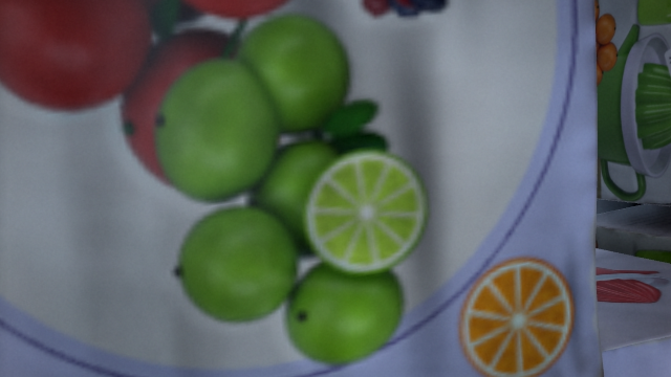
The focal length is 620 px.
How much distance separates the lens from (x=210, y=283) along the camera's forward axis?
0.254 ft

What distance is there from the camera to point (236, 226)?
0.08 metres

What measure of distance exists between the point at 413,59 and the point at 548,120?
0.070ft

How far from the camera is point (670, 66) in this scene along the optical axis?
0.940 ft

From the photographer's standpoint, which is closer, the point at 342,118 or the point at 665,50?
the point at 342,118

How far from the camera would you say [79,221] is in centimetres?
7.3

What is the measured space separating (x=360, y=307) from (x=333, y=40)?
35mm

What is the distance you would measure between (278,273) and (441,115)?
3.0 centimetres

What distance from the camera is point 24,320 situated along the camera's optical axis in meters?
0.07

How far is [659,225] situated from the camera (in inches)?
12.41

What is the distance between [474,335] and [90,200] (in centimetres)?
5.4

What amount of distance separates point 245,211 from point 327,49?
22mm

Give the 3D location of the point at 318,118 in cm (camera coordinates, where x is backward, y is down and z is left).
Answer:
(-7.7, -0.9, 0.2)

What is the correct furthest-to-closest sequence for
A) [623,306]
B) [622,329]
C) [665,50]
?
[665,50], [623,306], [622,329]

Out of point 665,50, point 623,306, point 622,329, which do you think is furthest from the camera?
point 665,50

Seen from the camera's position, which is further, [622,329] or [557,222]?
[622,329]

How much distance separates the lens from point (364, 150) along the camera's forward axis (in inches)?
3.10

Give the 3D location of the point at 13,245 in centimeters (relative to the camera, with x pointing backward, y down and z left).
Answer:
(-7.2, 0.7, 3.8)

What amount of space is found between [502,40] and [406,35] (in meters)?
0.01

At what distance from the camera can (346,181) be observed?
0.08 m

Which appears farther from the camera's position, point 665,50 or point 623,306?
point 665,50

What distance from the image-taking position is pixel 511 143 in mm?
83

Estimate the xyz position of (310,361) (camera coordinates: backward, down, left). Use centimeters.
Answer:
(-8.2, 2.3, 0.3)
